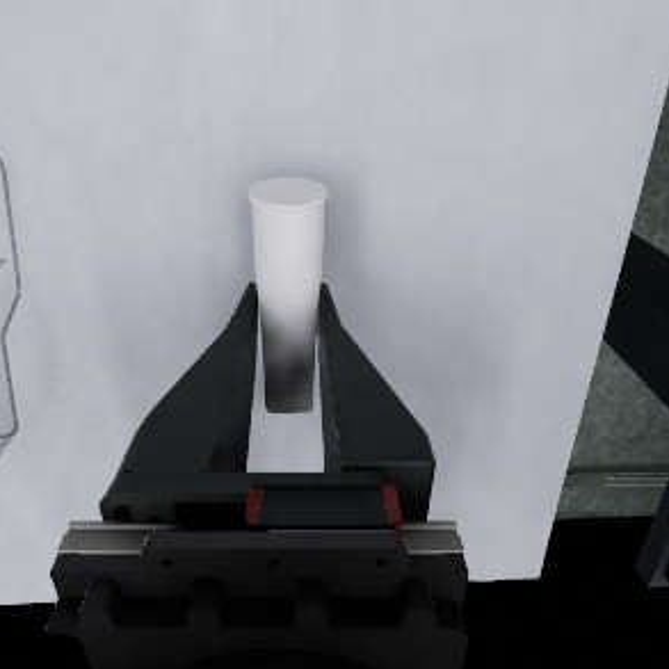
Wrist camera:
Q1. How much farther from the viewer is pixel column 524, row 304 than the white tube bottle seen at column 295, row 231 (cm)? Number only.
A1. 7.8

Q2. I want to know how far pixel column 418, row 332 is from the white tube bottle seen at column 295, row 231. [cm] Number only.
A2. 10.0

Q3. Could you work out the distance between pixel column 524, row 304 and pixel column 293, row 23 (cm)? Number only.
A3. 15.2

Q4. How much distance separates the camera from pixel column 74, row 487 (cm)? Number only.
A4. 27.0

